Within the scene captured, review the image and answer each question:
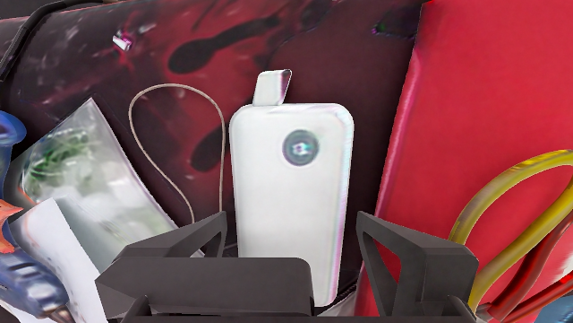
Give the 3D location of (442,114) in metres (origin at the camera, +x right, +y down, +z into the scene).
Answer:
(0.079, -0.024, 0.131)

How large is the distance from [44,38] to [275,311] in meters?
0.215

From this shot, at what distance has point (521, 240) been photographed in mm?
131

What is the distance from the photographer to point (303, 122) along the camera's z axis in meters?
0.141

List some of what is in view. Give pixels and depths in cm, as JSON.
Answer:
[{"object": "white power bank", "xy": [286, 166], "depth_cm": 15.0}, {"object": "scissors", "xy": [541, 235], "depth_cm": 12.8}]

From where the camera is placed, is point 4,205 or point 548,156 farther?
point 4,205

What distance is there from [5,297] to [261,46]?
0.228 meters

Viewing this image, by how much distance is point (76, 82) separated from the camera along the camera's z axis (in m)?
0.157

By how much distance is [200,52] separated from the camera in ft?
0.497

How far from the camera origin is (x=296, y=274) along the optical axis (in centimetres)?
8.4

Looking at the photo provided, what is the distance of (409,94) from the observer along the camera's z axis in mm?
143

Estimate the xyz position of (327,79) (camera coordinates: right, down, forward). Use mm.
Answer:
(24, -48, 153)

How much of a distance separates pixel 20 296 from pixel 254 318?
0.630ft

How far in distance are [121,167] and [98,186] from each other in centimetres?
1.8

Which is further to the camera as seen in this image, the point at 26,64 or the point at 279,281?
the point at 26,64

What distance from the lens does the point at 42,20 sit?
177 mm

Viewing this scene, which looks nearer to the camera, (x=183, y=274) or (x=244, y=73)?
(x=183, y=274)

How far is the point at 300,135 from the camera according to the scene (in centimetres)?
14.3
